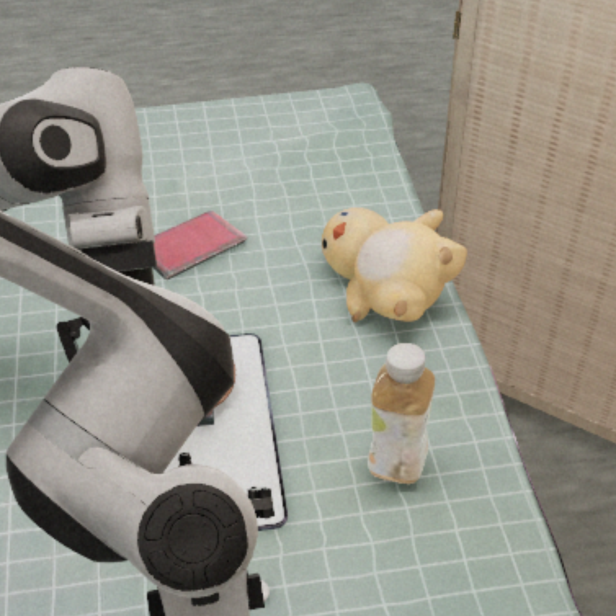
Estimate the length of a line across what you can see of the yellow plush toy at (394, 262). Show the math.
True span ≈ 12.1 cm
Endpoints: (394, 222), (394, 318)
Span in pixels = 318 − 222 = 96 px
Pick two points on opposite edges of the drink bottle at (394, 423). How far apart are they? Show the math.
True span ≈ 5.8 cm
Endpoints: (371, 422), (426, 426)
Span in pixels = √((426 − 371)² + (426 − 422)²) = 55 px
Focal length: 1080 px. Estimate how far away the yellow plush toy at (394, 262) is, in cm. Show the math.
Depth = focal length × true span / span in pixels = 1080 × 12.1 / 96 = 136.1 cm
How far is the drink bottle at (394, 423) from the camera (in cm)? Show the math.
Depth = focal length × true span / span in pixels = 1080 × 5.8 / 55 = 113.9 cm
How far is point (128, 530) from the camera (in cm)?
67.4
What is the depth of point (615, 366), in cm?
197.7
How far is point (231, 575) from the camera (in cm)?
69.1
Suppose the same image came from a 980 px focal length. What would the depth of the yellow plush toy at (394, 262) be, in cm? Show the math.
Depth = focal length × true span / span in pixels = 980 × 12.1 / 96 = 123.5 cm
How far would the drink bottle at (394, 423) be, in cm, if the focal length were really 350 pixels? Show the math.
Depth = focal length × true span / span in pixels = 350 × 5.8 / 55 = 36.9 cm
